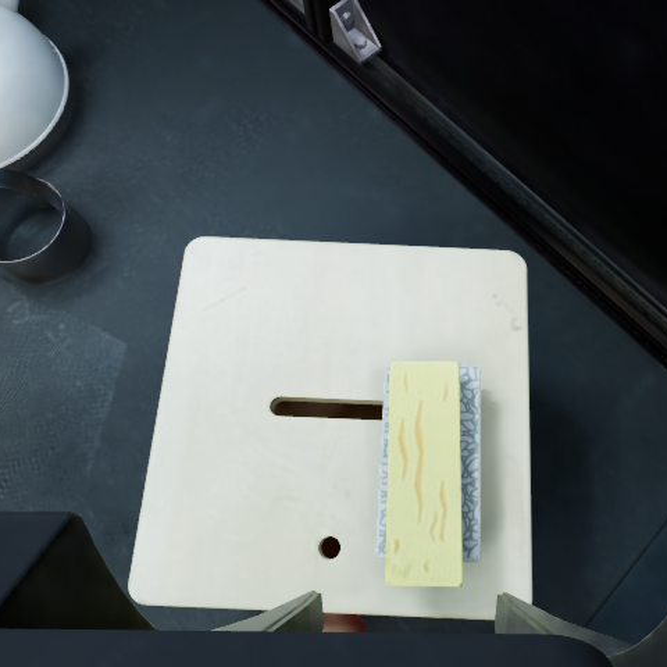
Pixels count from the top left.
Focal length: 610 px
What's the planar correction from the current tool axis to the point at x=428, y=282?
right 0.6 centimetres, up 2.8 centimetres
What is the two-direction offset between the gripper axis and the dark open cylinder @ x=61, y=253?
left 21.0 centimetres, up 0.8 centimetres
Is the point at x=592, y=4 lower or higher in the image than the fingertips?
higher
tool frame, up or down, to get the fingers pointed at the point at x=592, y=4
up
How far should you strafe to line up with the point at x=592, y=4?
right 7.6 centimetres
